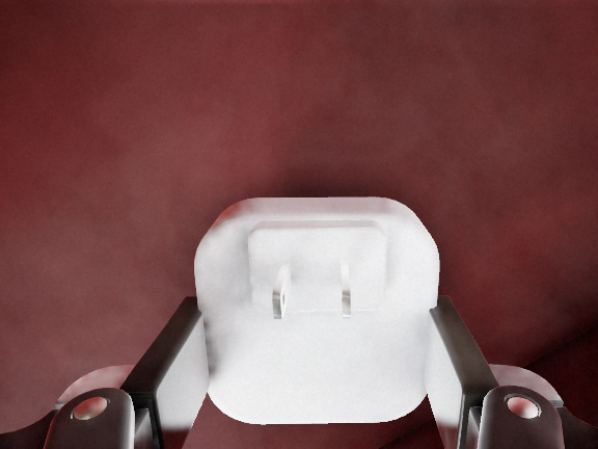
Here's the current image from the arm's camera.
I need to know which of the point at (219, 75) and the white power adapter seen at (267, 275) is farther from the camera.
point at (219, 75)
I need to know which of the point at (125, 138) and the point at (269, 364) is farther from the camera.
point at (125, 138)
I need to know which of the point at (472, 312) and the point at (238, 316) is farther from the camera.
point at (472, 312)
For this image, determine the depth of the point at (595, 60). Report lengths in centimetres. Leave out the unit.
11.9
